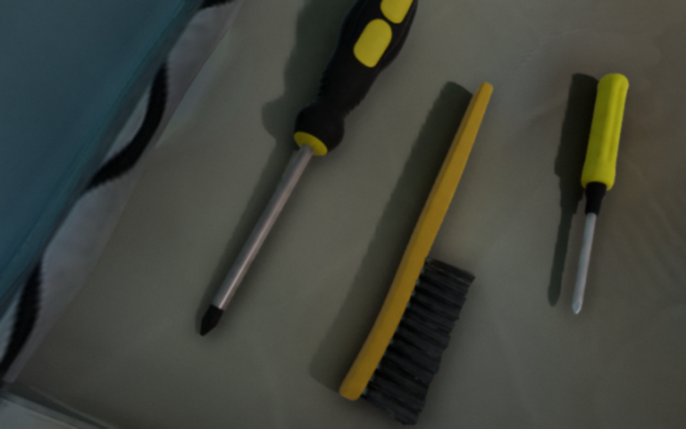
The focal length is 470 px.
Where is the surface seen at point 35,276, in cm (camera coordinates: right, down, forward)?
(-12.4, 2.5, 19.0)

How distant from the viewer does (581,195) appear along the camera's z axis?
24.3cm

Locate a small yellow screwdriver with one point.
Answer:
(602, 163)

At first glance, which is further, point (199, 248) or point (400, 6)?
point (400, 6)

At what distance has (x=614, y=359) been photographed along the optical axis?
8.49 inches

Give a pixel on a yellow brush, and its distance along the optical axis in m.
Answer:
(404, 365), 0.187 m

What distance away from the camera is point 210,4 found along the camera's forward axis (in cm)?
25.2

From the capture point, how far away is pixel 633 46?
27.7 cm

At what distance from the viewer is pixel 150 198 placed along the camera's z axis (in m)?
0.215

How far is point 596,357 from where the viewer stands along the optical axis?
0.215m

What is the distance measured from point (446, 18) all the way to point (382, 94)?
67 millimetres

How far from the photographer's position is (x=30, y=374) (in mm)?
184

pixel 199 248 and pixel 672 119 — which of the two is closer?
pixel 199 248

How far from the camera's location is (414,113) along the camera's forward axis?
249 millimetres

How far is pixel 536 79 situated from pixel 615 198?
0.258 feet

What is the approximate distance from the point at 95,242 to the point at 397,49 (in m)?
0.167

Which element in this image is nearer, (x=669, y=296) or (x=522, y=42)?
(x=669, y=296)

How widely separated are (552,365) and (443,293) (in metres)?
0.064

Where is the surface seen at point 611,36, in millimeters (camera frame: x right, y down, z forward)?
(159, -106, 279)
